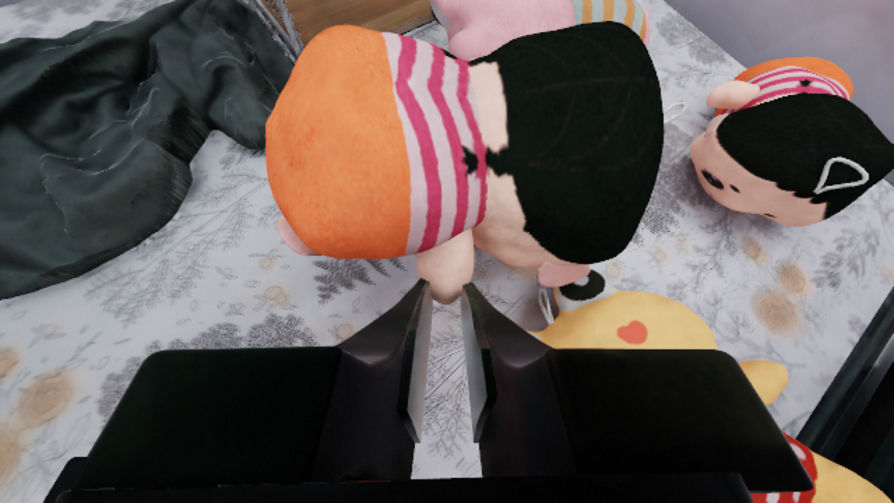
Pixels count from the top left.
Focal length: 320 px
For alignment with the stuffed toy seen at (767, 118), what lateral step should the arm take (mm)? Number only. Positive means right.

236

